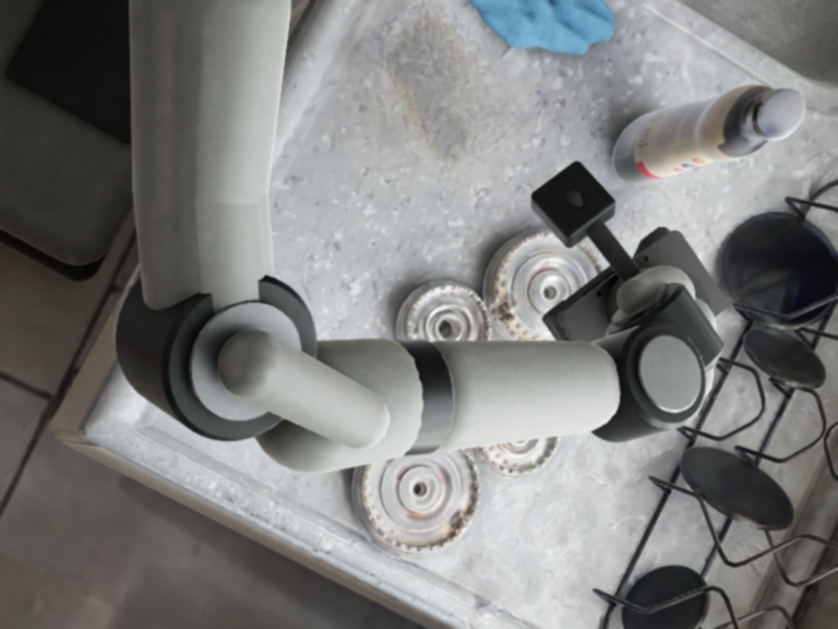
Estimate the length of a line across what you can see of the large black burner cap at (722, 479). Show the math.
Actual span ≈ 9.5 cm
Edges: (681, 456), (793, 520)
Span in pixels = √((793 - 681)² + (520 - 456)²) = 129 px
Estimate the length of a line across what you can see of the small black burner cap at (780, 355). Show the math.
Actual span ≈ 7.0 cm
Edges: (745, 334), (824, 382)
Span in pixels = √((824 - 745)² + (382 - 334)²) = 92 px
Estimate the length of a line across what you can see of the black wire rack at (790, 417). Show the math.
Actual span ≈ 6.2 cm
Edges: (770, 460), (806, 387)
Span in pixels = √((806 - 770)² + (460 - 387)²) = 81 px
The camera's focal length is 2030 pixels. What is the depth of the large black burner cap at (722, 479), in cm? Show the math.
Depth = focal length × actual span / span in pixels = 2030 × 9.5 / 129 = 149.5 cm
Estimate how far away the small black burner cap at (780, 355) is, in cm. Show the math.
Depth = focal length × actual span / span in pixels = 2030 × 7.0 / 92 = 154.5 cm
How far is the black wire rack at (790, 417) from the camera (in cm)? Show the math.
Depth = focal length × actual span / span in pixels = 2030 × 6.2 / 81 = 155.4 cm
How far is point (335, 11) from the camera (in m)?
1.478
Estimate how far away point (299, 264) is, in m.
1.476
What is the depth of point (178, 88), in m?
0.969
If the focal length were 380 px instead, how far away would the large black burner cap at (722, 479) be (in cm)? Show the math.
Depth = focal length × actual span / span in pixels = 380 × 9.5 / 129 = 28.0 cm
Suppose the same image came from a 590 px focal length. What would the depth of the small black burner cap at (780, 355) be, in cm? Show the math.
Depth = focal length × actual span / span in pixels = 590 × 7.0 / 92 = 44.9 cm
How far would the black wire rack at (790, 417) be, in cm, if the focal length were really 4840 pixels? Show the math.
Depth = focal length × actual span / span in pixels = 4840 × 6.2 / 81 = 370.5 cm
